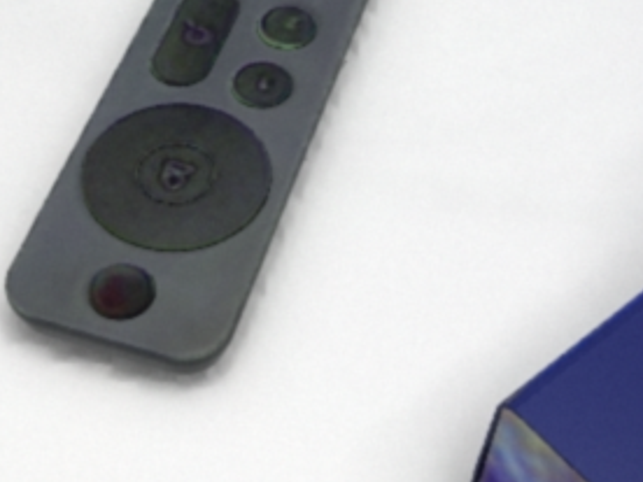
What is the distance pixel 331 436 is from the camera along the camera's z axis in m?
0.25

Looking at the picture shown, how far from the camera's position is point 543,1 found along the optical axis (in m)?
0.32

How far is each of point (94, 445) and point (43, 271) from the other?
3.5cm

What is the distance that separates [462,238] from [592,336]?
0.07 metres

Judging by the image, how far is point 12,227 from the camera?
0.28 m

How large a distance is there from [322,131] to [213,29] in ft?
0.11

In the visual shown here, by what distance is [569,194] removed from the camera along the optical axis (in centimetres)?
28.7

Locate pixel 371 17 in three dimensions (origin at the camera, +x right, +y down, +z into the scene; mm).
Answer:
(12, -52, 316)

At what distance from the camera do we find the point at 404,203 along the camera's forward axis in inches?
11.17

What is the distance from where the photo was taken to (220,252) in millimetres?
262

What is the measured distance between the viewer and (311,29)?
29.9 centimetres

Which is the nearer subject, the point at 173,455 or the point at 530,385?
the point at 530,385

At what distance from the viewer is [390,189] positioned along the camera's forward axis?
286 millimetres

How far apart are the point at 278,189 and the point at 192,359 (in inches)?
1.69

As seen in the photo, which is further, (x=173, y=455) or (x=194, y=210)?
(x=194, y=210)

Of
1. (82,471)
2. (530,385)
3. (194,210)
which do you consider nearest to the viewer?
(530,385)

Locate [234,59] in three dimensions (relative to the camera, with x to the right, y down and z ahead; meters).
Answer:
(-0.019, -0.039, 0.293)
